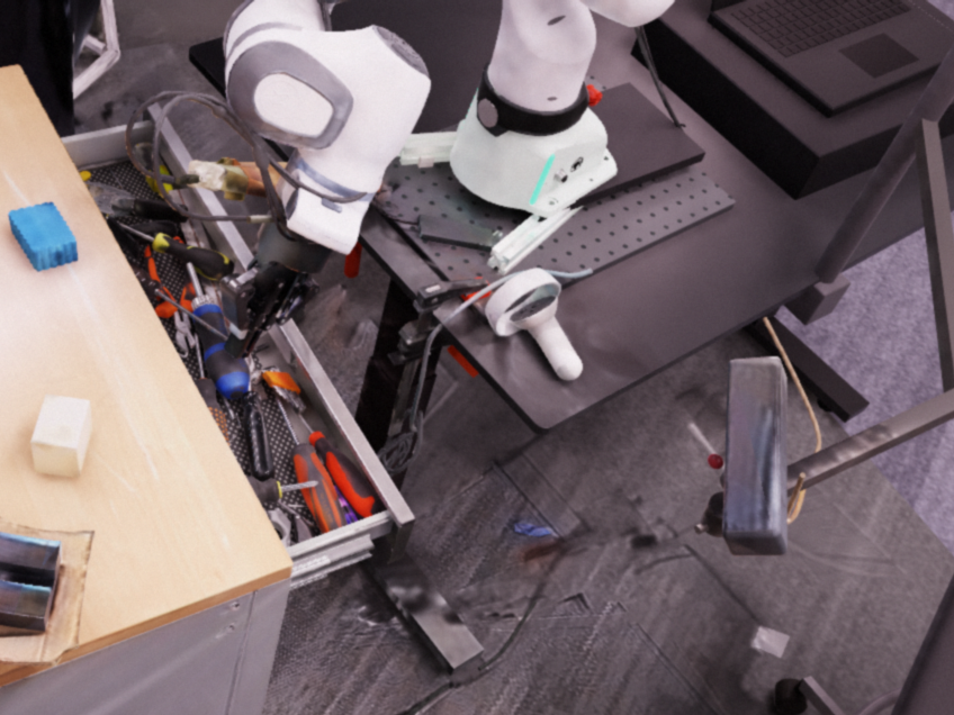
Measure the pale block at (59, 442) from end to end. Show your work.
Real size ~ 6.7 cm
Endpoints: (55, 474), (67, 396)
Apparent size = sqrt((67 - 55)**2 + (474 - 396)**2) = 79 px
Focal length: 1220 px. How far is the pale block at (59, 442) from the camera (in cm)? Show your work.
Depth = focal length * real size / apparent size = 1220 * 6.7 / 79 = 103.5 cm
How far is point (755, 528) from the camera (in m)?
0.880
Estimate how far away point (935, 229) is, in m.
1.265
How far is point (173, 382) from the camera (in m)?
1.139
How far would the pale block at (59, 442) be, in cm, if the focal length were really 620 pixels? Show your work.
Depth = focal length * real size / apparent size = 620 * 6.7 / 79 = 52.6 cm
